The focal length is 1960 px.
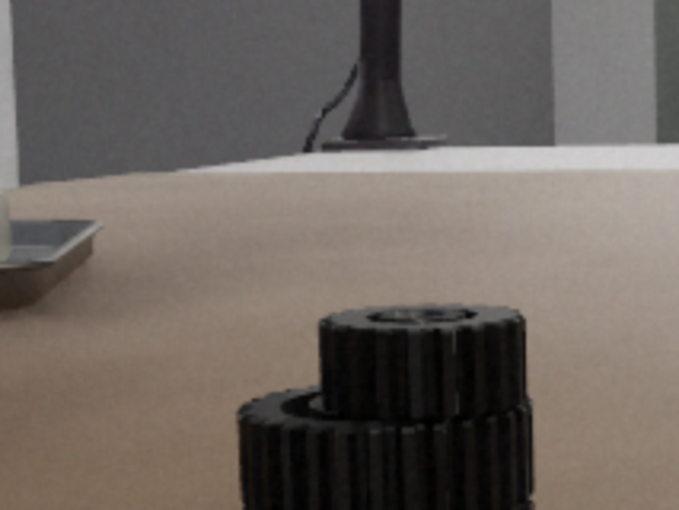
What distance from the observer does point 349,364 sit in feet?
0.667

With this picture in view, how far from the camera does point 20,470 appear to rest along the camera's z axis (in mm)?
296

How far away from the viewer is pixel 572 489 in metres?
0.266

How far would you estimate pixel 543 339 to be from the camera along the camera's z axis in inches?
16.17

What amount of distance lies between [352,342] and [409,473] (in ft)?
0.049

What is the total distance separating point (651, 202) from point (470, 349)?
59.3 centimetres

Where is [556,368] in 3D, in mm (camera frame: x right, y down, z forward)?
(41, 22, 372)

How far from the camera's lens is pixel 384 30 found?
1.347 metres

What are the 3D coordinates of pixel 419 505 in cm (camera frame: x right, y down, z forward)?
(0.8, 2.6, 20.2)

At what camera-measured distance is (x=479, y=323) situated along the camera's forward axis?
0.203 metres

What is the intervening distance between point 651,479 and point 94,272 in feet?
1.090

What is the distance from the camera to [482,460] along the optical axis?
0.670ft

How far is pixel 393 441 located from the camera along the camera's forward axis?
0.659 feet
